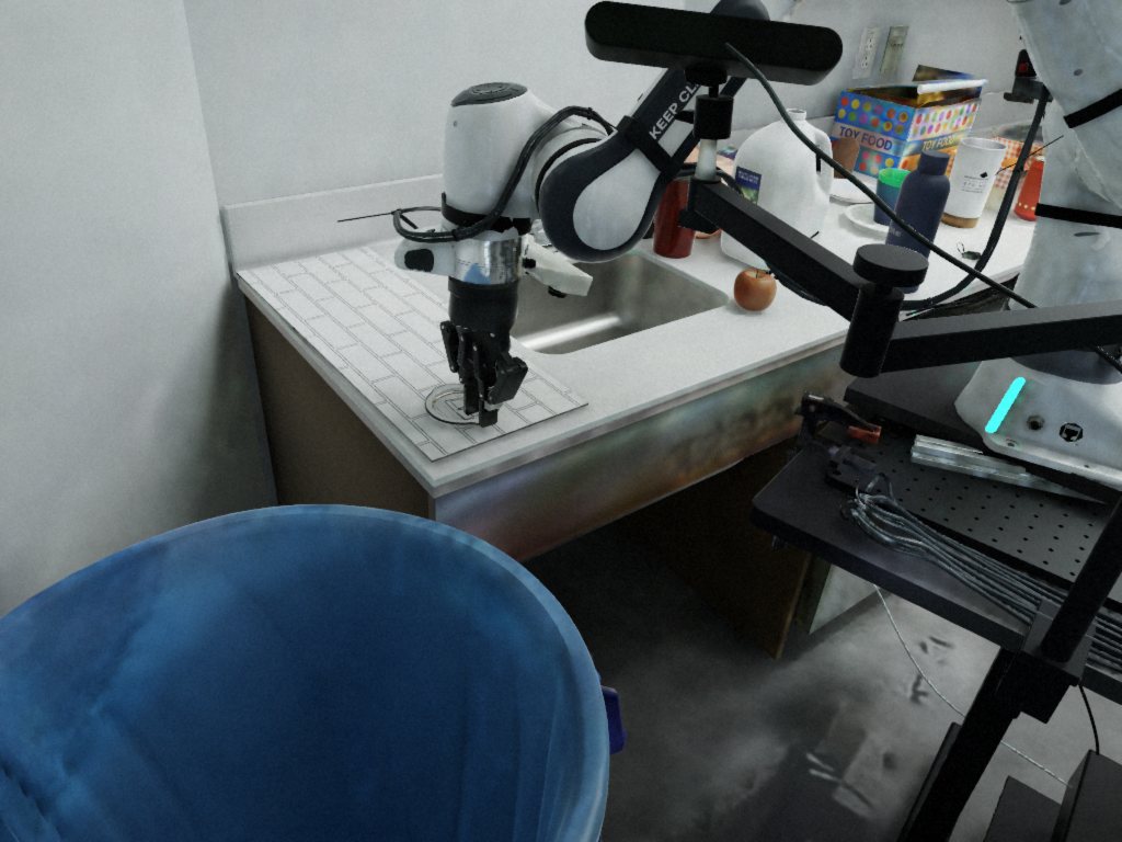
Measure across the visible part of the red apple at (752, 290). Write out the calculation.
Real size ≈ 6.4 cm
Edges: (733, 290), (776, 290)
Size in pixels = 776 - 733 = 43 px
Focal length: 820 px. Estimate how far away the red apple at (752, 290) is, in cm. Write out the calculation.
Depth = focal length × real size / size in pixels = 820 × 6.4 / 43 = 122.0 cm
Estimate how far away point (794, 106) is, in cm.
189.1
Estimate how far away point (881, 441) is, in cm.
102.9
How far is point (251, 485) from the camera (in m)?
1.45
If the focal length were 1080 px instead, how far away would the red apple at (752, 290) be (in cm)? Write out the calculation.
Depth = focal length × real size / size in pixels = 1080 × 6.4 / 43 = 160.7 cm
